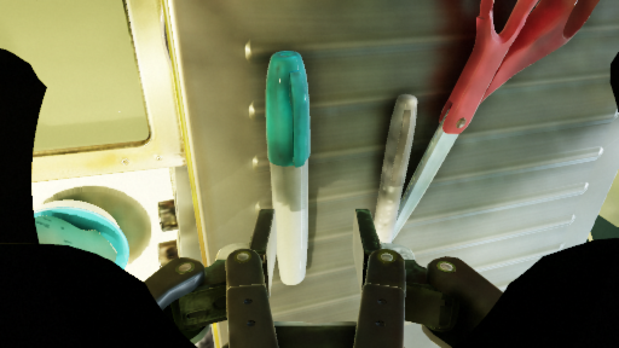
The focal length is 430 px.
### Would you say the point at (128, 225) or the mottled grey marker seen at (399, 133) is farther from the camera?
The point at (128, 225)

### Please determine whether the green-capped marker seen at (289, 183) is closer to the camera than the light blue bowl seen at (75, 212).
Yes

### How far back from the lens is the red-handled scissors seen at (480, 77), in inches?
8.3 in

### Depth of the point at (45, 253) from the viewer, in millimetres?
16 mm

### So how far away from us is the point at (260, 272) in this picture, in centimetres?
13.7 cm

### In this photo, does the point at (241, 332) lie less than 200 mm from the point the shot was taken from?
Yes

